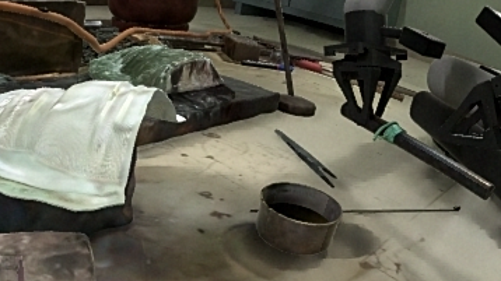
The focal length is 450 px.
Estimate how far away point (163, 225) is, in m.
0.439
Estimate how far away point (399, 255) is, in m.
0.455
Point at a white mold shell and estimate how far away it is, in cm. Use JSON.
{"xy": [56, 143], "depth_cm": 31.5}
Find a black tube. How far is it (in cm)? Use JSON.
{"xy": [484, 190], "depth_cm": 41.8}
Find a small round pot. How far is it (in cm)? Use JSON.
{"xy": [297, 231], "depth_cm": 41.1}
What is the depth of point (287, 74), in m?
0.870
